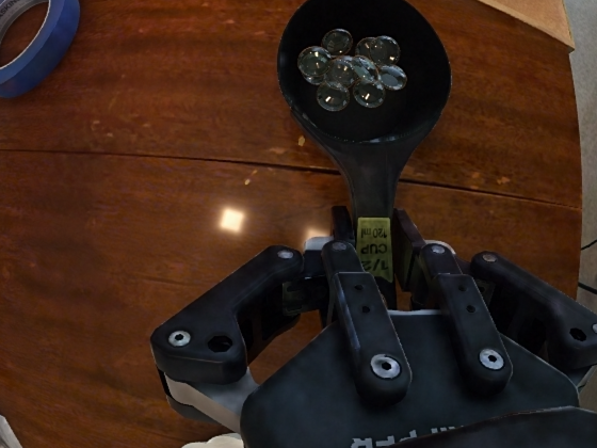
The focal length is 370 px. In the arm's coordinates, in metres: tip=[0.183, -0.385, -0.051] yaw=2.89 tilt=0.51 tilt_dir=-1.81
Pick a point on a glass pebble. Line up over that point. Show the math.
Glass pebble: pixel (372, 96)
Going straight down, the gripper lands at: (355, 229)
Error right in the image ≈ 0.004 m
Error up in the image ≈ 0.068 m
Image right, in the arm's axes = (cos(yaw), sin(yaw)) = (cos(2.89), sin(2.89)) = (-0.969, 0.249)
Image up, in the arm's axes = (-sin(yaw), cos(yaw)) = (-0.249, -0.969)
Move = error right * image right + error up * image up = 0.004 * (-0.969, 0.249) + 0.068 * (-0.249, -0.969) = (-0.021, -0.065) m
New position = tip + move = (0.183, -0.385) + (-0.021, -0.065) = (0.162, -0.450) m
Length of the move = sqrt((-0.021)^2 + (-0.065)^2) = 0.068 m
Lined up before moving (within 0.02 m)? 0.068 >= 0.02, so no
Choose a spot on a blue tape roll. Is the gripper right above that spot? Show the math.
Blue tape roll: pixel (9, 81)
Going straight down, the gripper lands at: (355, 229)
Error right in the image ≈ -0.246 m
Error up in the image ≈ 0.097 m
Image right, in the arm's axes = (cos(yaw), sin(yaw)) = (cos(2.89), sin(2.89)) = (-0.969, 0.249)
Image up, in the arm's axes = (-sin(yaw), cos(yaw)) = (-0.249, -0.969)
Move = error right * image right + error up * image up = -0.246 * (-0.969, 0.249) + 0.097 * (-0.249, -0.969) = (0.214, -0.155) m
New position = tip + move = (0.183, -0.385) + (0.214, -0.155) = (0.397, -0.540) m
Length of the move = sqrt(0.214^2 + (-0.155)^2) = 0.264 m
Lined up (within 0.02 m)? 0.264 >= 0.02, so no
